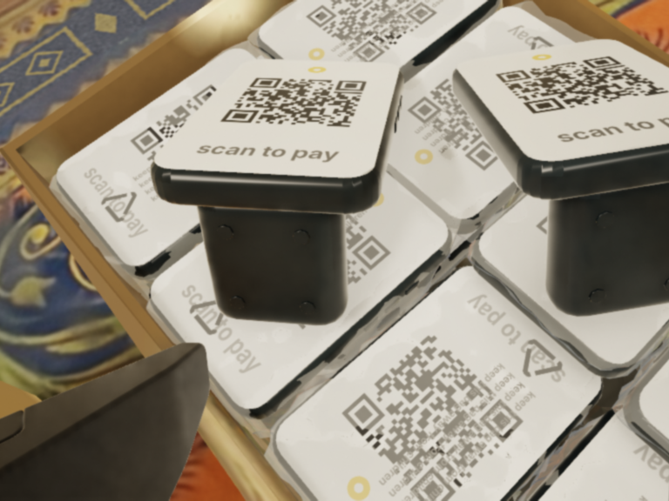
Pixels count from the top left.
Input: What's the depth to point x=578, y=285?
Output: Roughly 26.4 centimetres.
Input: Measure the straight-line distance from point x=578, y=285 to point x=77, y=406.
Output: Roughly 23.3 centimetres.
Input: closer one? point x=319, y=194 / point x=322, y=103
Output: Point x=319, y=194.
Input: Depth-wise, point x=77, y=406 or point x=651, y=123: which comes first?
Output: Point x=77, y=406.
Input: the depth at point x=318, y=232?
Output: Roughly 26.2 centimetres.
Input: What's the camera's distance to point x=237, y=259?
Output: Roughly 27.7 centimetres.
Input: Straight-line distance, point x=322, y=103 to point x=318, y=232?
Output: Roughly 8.2 centimetres.
Input: Point x=651, y=123 and point x=319, y=194: distance?
Output: Roughly 14.1 centimetres.
